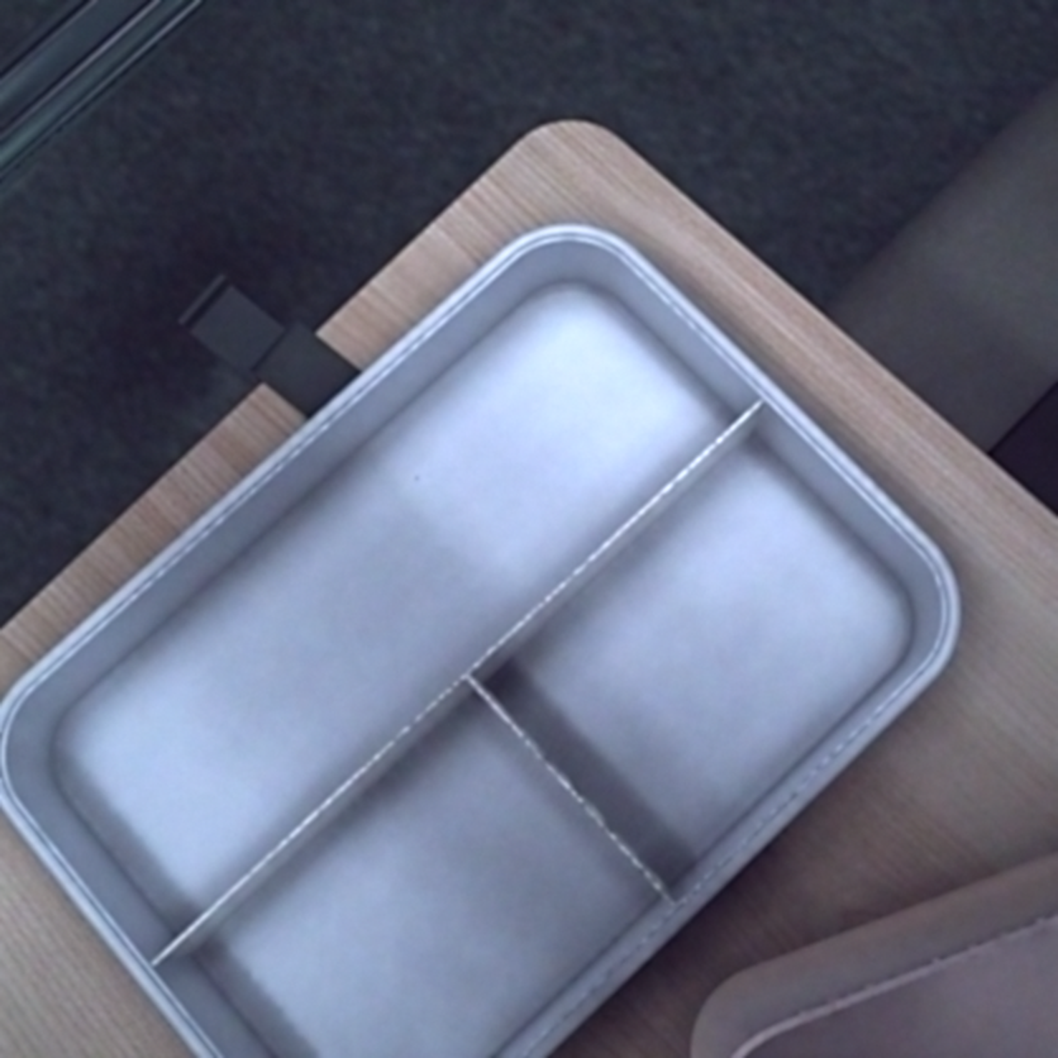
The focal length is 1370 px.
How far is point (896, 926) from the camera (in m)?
0.313
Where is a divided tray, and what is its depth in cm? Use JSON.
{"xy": [485, 772], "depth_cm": 36.3}
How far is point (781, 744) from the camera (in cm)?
35.9
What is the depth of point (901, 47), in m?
1.083
